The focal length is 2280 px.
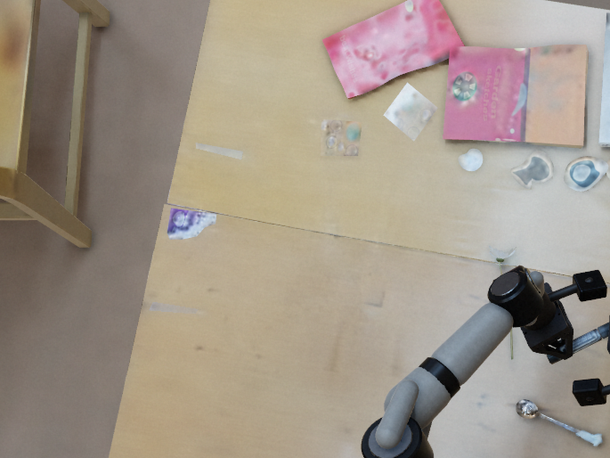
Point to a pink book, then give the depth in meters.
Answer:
(504, 92), 3.646 meters

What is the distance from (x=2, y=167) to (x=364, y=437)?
1.19 meters

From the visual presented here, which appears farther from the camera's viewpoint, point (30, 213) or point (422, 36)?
point (30, 213)

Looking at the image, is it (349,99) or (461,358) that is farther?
(349,99)

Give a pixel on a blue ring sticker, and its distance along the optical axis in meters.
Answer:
(575, 178), 3.615 meters

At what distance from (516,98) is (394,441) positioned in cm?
76.9

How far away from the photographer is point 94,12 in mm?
4535

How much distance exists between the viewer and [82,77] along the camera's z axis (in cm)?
450.1

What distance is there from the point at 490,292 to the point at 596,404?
28.4 centimetres

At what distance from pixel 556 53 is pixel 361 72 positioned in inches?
12.60

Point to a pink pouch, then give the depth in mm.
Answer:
[384,55], 3710 mm

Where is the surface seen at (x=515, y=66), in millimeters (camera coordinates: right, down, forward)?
(337, -261, 3649)

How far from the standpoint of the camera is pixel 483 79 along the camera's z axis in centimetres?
365.6

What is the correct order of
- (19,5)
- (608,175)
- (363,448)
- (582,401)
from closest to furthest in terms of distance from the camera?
(363,448), (582,401), (608,175), (19,5)

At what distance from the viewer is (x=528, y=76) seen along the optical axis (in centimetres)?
364.2

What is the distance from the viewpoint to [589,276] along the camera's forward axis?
11.017 feet

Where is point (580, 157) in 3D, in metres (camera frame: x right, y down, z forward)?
(0.437, -0.114, 3.619)

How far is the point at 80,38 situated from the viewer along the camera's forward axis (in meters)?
4.51

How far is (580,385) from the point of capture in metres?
3.37

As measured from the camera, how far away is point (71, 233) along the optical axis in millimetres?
4442
